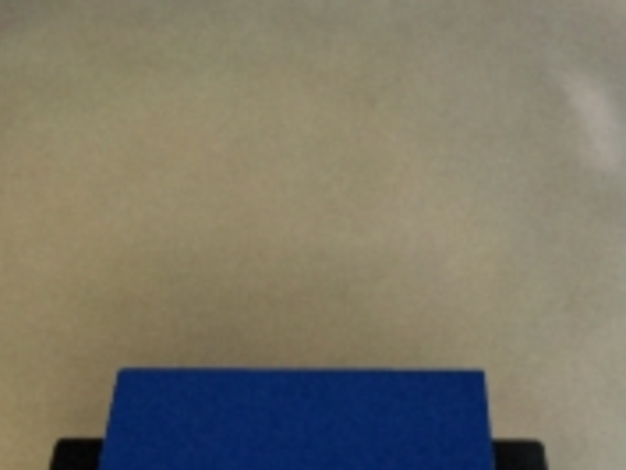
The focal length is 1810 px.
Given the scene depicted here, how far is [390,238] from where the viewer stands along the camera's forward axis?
17.9 centimetres

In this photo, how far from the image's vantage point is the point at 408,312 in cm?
18.3

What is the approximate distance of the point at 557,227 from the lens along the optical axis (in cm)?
17.7

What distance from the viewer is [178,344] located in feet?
0.608

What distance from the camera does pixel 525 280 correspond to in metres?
0.181

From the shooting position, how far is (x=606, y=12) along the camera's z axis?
149mm

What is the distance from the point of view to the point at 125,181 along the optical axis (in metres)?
0.176

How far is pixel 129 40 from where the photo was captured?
0.168 meters

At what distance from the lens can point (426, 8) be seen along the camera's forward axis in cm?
16.3

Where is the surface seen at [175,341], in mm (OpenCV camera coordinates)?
(-14, 11, 185)
